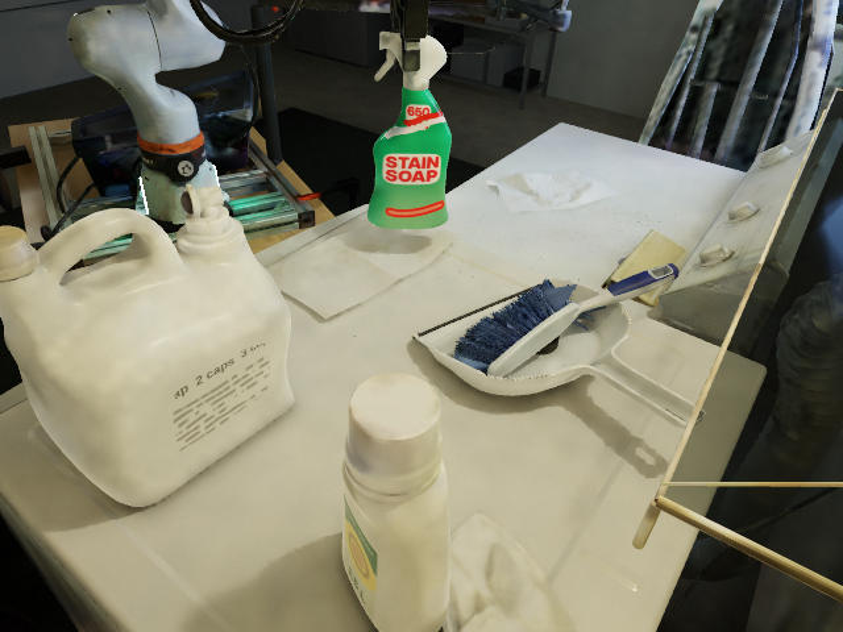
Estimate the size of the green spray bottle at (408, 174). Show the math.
Real size: about 19.5 cm
Edges: (407, 229), (412, 90)
Size in the image = sqrt((412 - 407)^2 + (229 - 90)^2) = 139 px
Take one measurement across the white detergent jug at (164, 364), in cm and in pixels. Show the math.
Real size: about 26.1 cm
Edges: (81, 219), (218, 459)
Size in the image = sqrt((218 - 81)^2 + (459 - 219)^2) = 276 px
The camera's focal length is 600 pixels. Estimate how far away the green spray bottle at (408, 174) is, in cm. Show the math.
Distance = focal length * real size / size in the image = 600 * 19.5 / 139 = 84.2 cm
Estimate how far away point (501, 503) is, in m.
0.59
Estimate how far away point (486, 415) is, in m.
0.68
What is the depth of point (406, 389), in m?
0.40
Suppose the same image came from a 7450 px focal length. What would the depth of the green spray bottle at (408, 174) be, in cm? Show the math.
Distance = focal length * real size / size in the image = 7450 * 19.5 / 139 = 1045.1 cm
